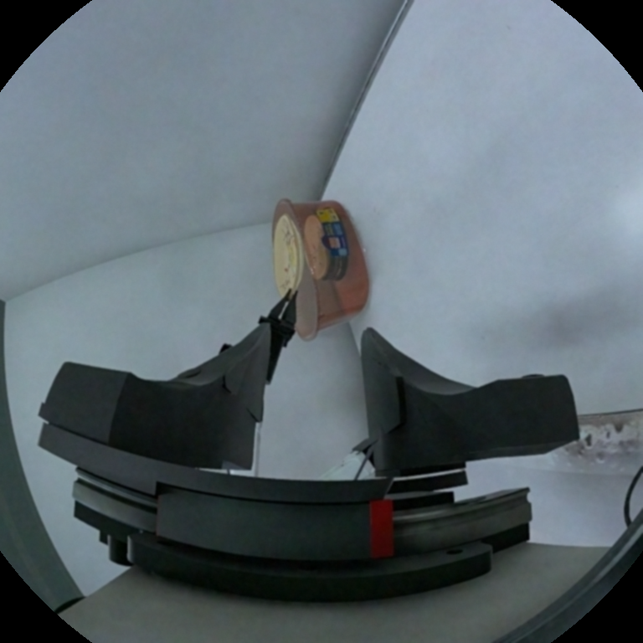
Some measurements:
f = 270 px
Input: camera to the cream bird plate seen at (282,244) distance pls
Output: 653 millimeters
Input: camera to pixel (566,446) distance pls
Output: 240 millimeters
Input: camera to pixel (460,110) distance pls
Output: 282 millimeters
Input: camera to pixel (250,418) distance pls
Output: 113 millimeters
